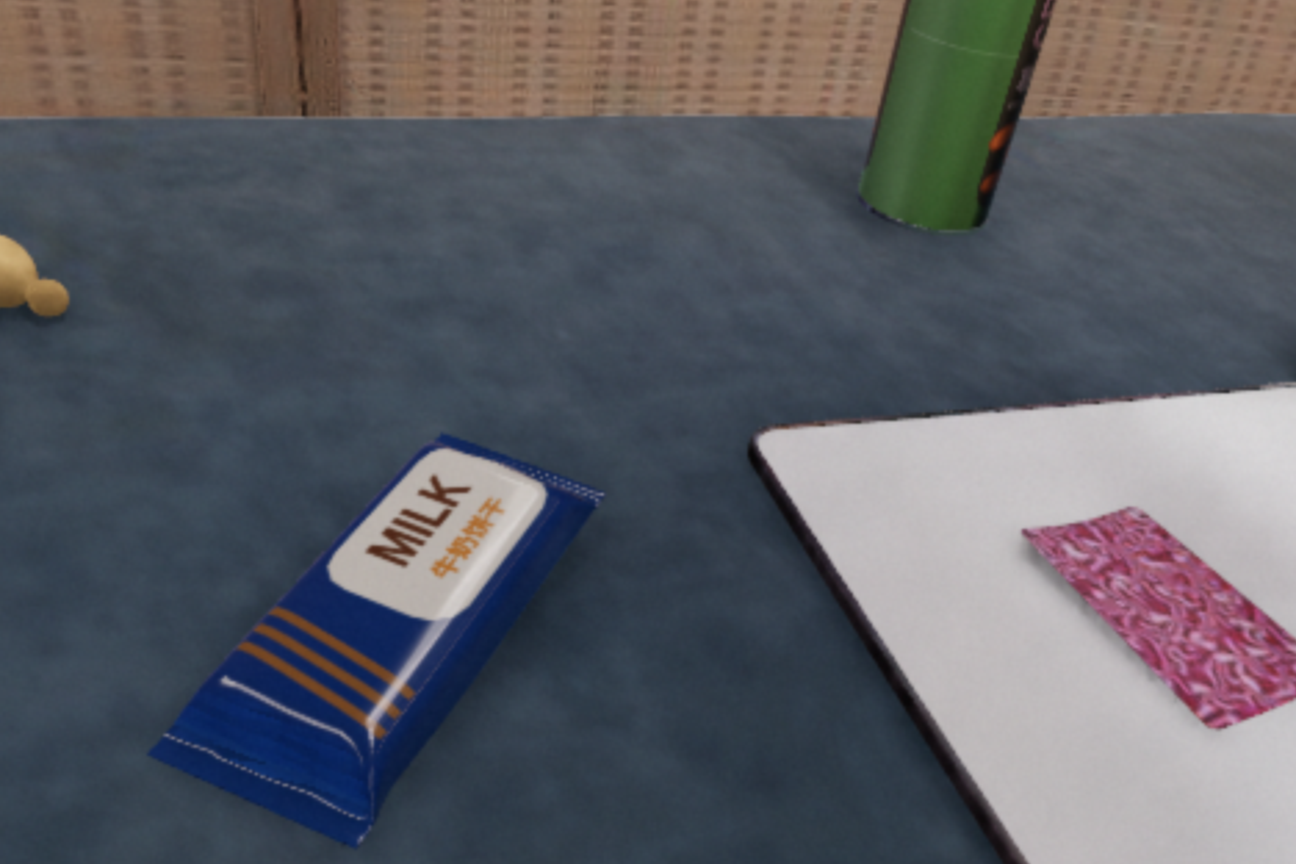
How far does the blue cookie pack extend at its longest? Give it in cm.
~11.5 cm
How wide does the hand have to open to take the blue cookie pack? Give it in cm.
~5.0 cm
Please report the distance between the lens and the green chips can @ (976, 76). Give it in cm.
~54.7 cm
